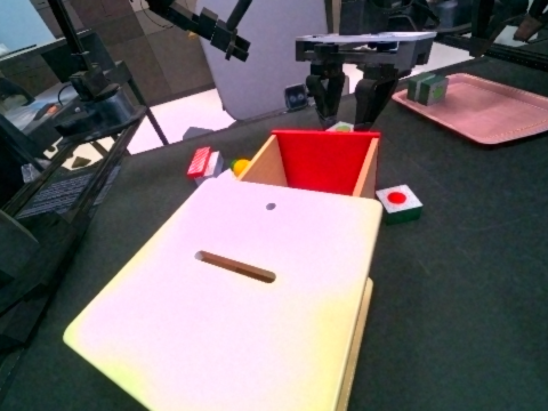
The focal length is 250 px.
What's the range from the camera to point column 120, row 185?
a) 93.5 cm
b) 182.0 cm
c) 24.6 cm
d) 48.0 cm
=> d
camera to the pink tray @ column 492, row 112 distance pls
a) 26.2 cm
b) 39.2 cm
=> b
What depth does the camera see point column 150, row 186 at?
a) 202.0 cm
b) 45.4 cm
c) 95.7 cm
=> b
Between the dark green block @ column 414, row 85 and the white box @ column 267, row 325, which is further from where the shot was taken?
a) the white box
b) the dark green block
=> b
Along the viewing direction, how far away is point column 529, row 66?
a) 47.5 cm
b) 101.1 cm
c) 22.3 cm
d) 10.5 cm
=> a
